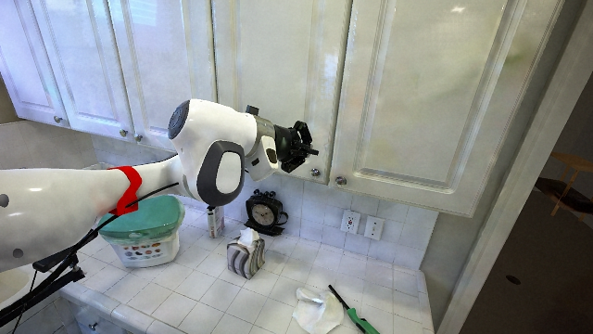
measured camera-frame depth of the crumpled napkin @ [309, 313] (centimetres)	85.9
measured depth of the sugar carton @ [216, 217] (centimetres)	115.9
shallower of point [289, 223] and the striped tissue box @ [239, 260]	striped tissue box @ [239, 260]
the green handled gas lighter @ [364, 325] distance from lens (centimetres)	81.6
